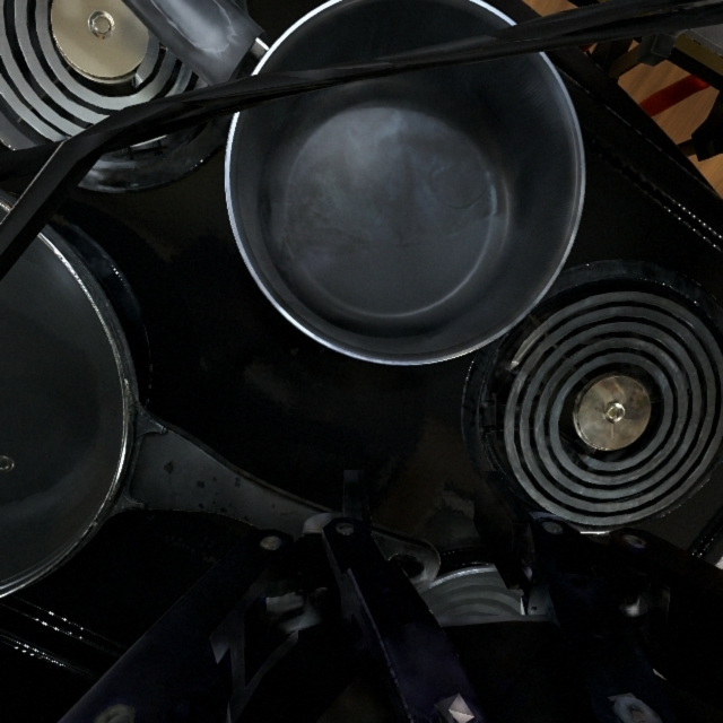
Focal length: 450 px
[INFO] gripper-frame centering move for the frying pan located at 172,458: Left: 130 millimetres, then down: 30 millimetres
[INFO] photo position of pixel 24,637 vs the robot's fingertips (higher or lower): Lower
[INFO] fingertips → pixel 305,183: 235 millimetres
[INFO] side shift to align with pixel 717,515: Right: 293 millimetres
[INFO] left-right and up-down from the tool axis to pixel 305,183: Left: 52 millimetres, then up: 142 millimetres
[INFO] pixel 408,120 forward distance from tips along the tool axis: 183 millimetres
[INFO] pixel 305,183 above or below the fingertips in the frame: Above
